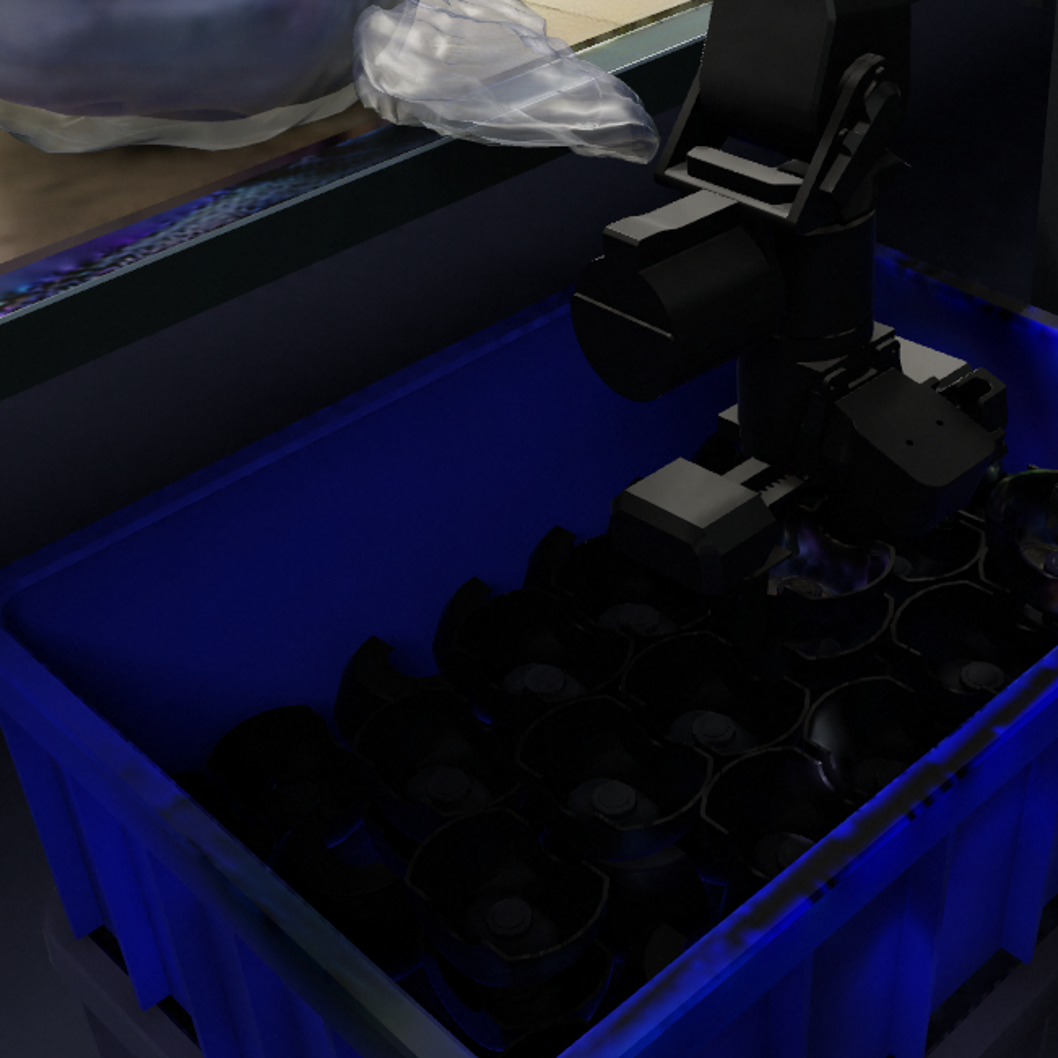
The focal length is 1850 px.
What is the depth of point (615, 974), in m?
0.82
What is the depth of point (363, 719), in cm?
88.2
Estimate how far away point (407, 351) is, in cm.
217.0
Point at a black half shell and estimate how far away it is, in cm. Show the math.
Position in the image: (535, 915)
Edges: (455, 966), (540, 842)
Size in the image = √((540 − 455)² + (966 − 842)²) = 150 px
Real size ≈ 6.3 cm
Distance from the camera = focal length × real size / size in the image = 1850 × 6.3 / 150 = 77.7 cm
